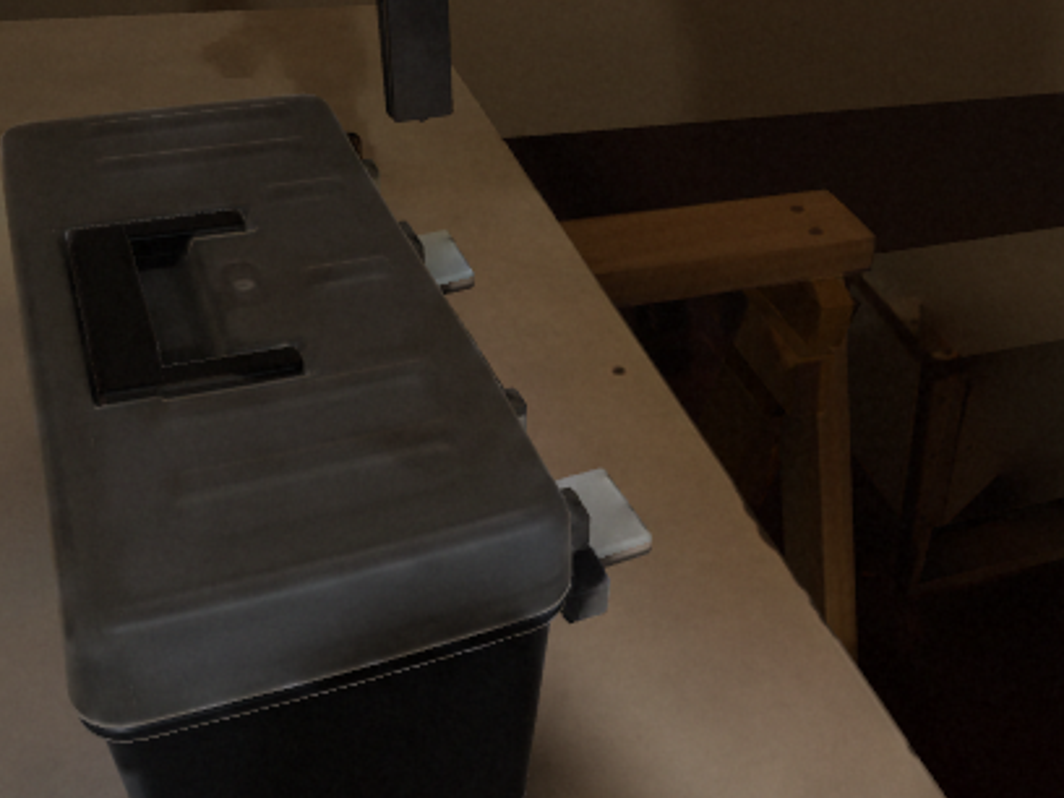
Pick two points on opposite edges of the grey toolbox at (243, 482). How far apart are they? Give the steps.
Physical size ≈ 13.3 cm
Edges: (44, 508), (533, 445)
Size in pixels = √((533 - 44)² + (508 - 445)²) = 493 px
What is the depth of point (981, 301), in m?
1.64
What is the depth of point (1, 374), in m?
0.63
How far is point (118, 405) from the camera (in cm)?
39.6
